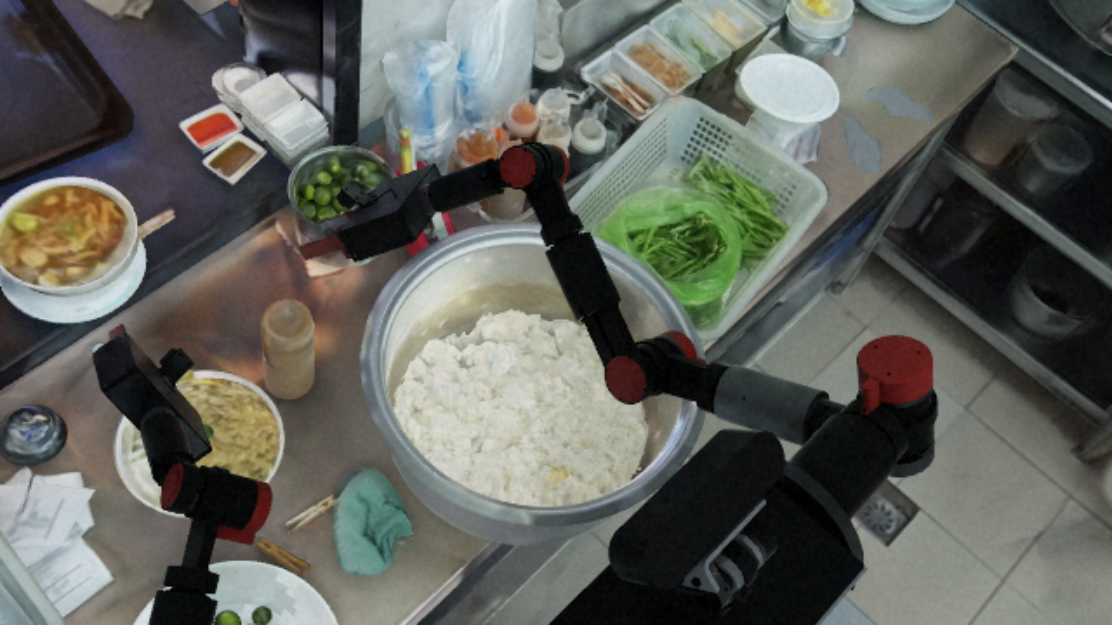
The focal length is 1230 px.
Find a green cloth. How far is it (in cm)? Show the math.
Location: (362, 509)
Edges: (373, 468), (373, 574)
Size in the image = 574 − 468 = 106 px
Actual size ≈ 14.1 cm
Depth = focal length × actual size / size in the image = 1230 × 14.1 / 106 = 163.6 cm
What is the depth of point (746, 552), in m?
0.908
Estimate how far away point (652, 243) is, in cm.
185.5
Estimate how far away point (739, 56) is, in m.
2.137
